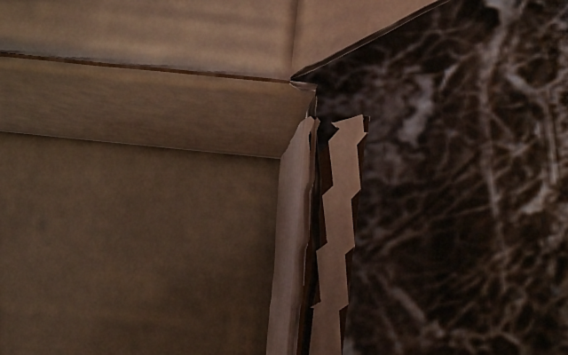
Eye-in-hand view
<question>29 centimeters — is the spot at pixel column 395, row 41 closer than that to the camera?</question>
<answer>Yep.</answer>
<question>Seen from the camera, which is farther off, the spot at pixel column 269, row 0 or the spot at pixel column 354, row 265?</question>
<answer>The spot at pixel column 354, row 265.</answer>
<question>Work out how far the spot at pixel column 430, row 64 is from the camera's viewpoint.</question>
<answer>~14.3 centimeters.</answer>
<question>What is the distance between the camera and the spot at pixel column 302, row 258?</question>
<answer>~8.8 centimeters.</answer>
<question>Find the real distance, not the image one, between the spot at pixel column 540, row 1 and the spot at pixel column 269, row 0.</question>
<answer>~7.9 centimeters.</answer>
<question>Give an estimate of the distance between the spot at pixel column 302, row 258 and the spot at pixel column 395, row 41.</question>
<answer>~7.2 centimeters.</answer>
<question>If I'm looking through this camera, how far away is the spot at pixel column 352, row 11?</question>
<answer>~9.0 centimeters.</answer>
